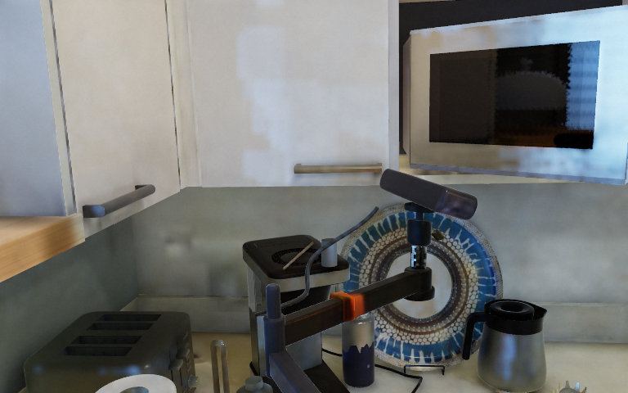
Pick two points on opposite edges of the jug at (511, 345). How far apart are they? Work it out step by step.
Physical size ~ 17.9 cm
Endpoints: (462, 345), (544, 345)
Size in pixels = 544 - 462 = 82 px
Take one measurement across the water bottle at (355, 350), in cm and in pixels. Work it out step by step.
Physical size ~ 7.6 cm
Endpoints: (341, 350), (374, 350)
Size in pixels = 374 - 341 = 33 px
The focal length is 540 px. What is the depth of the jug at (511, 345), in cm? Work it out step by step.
Depth = focal length * physical size / size in pixels = 540 * 17.9 / 82 = 117.9 cm
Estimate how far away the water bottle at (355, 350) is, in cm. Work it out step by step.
Depth = focal length * physical size / size in pixels = 540 * 7.6 / 33 = 124.4 cm
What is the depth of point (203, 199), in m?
1.529
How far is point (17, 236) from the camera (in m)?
0.609
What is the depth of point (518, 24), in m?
0.888
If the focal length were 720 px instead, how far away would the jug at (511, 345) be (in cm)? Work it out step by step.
Depth = focal length * physical size / size in pixels = 720 * 17.9 / 82 = 157.2 cm
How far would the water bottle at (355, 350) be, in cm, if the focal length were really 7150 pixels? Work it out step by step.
Depth = focal length * physical size / size in pixels = 7150 * 7.6 / 33 = 1646.7 cm
